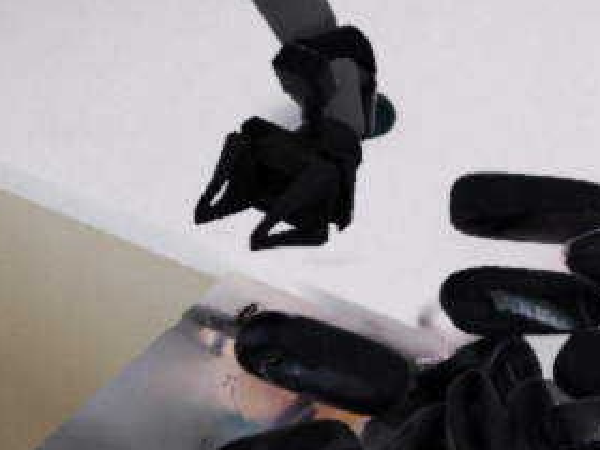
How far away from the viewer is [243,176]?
1.27 m

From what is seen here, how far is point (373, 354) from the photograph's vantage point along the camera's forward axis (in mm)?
1383

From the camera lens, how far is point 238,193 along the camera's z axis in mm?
1279

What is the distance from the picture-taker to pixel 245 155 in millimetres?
1261

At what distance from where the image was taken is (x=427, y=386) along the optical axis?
1.40 meters

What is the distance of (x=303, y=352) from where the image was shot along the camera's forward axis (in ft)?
4.52
